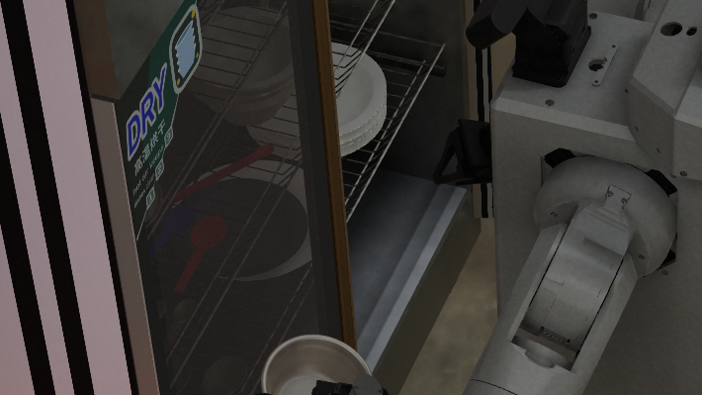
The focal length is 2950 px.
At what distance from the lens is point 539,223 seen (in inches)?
126.20

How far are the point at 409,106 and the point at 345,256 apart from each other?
431mm

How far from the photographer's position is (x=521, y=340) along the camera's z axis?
3.106 metres

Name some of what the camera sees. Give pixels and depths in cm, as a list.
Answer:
- wire dish rack [393, 56]: 468.2 cm

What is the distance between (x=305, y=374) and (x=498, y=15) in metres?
0.817

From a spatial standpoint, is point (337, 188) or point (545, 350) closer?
point (545, 350)

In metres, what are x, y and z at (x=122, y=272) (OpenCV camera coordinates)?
(-0.270, 0.089, 3.475)

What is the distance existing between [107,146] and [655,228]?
62.9 centimetres

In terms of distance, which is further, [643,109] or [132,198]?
[132,198]

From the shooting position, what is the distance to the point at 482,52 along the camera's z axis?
4635 millimetres

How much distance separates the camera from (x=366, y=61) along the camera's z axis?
4.566 metres

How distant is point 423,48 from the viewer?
4651 mm

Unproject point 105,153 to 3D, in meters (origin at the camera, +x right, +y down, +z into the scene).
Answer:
(-0.278, -0.049, 3.336)

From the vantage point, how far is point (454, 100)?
15.441 feet

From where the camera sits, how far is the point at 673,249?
10.632ft

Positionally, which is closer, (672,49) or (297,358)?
(672,49)

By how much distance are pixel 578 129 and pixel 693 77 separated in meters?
0.156

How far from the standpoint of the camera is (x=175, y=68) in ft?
11.214
